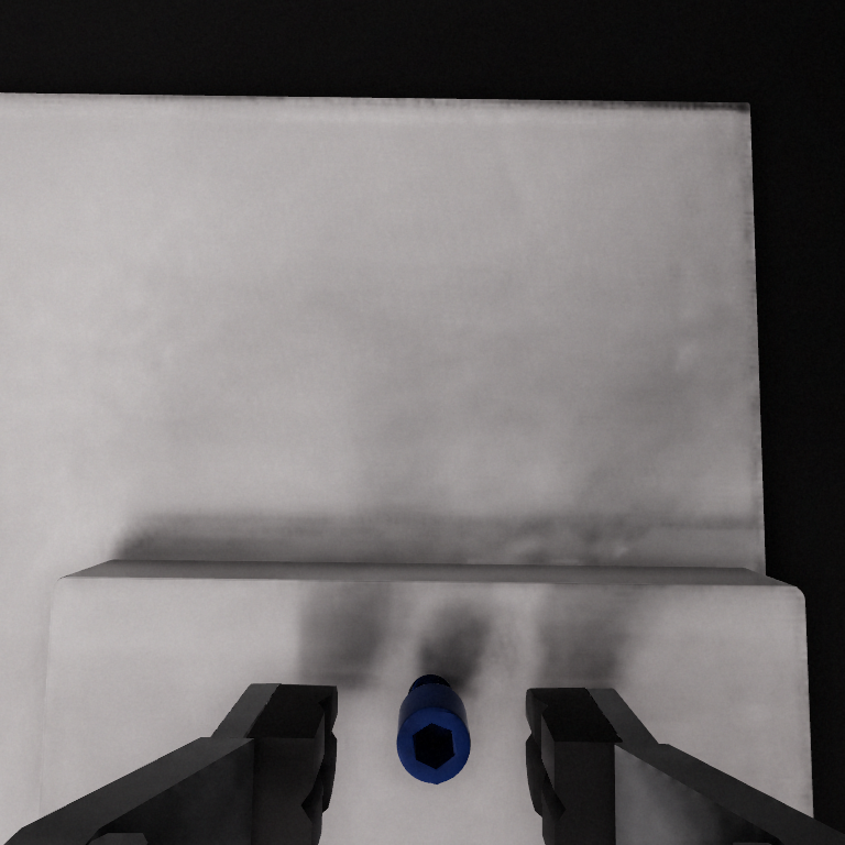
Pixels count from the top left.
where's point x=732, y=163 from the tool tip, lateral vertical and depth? right: 74 mm; up: 119 mm; forward: 22 mm
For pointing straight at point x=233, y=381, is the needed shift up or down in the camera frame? up
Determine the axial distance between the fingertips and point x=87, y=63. roughly 27 mm
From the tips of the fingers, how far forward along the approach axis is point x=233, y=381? roughly 21 mm
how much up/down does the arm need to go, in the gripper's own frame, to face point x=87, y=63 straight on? up: 150 mm
